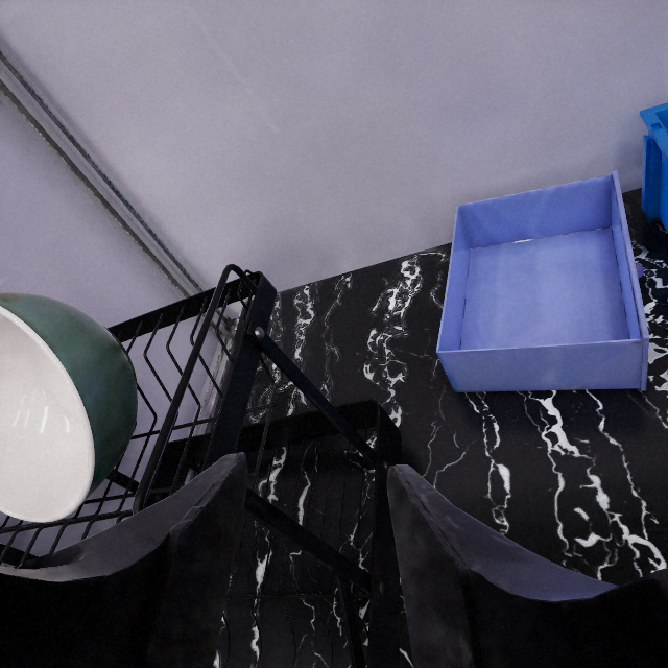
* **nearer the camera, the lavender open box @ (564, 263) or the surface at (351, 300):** the lavender open box @ (564, 263)
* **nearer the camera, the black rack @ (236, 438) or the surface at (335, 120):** the black rack @ (236, 438)
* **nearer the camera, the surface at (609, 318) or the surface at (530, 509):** the surface at (530, 509)
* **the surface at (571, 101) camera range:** 52 cm
